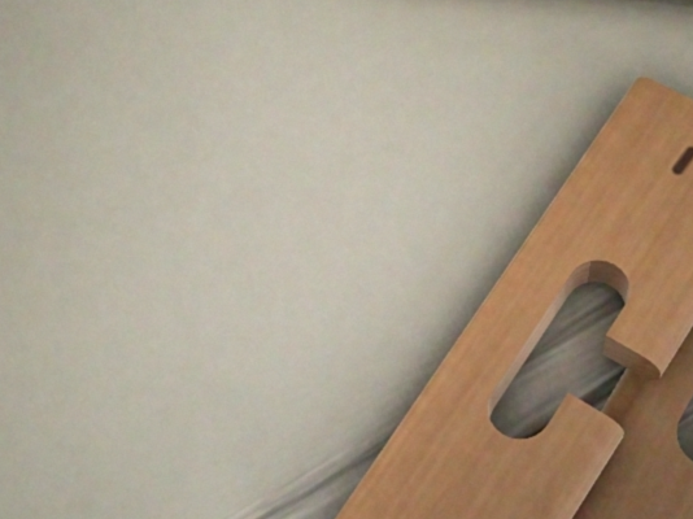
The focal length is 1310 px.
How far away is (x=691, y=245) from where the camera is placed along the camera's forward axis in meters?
0.195

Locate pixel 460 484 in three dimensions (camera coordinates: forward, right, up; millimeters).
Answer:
(185, 16, -32)

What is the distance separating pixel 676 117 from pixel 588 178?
1.7 centimetres

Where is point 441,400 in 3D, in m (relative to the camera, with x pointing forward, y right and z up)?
(0.190, 0.014, -0.020)

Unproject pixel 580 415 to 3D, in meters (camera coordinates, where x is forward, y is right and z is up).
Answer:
(0.187, 0.033, -0.022)

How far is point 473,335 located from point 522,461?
0.066 ft

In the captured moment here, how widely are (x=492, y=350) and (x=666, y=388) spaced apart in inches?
1.10

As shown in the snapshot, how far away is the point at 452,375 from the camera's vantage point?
19.2 centimetres

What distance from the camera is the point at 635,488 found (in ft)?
0.637

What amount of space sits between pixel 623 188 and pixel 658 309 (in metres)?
0.020

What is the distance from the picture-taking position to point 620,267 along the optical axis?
0.195m

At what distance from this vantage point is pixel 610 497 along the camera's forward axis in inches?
7.60

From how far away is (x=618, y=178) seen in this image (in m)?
0.201

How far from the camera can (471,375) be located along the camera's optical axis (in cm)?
19.1

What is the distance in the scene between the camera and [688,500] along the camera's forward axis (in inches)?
7.68

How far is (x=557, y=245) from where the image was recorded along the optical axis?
7.78 inches

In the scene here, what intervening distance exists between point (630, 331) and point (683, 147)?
0.103ft
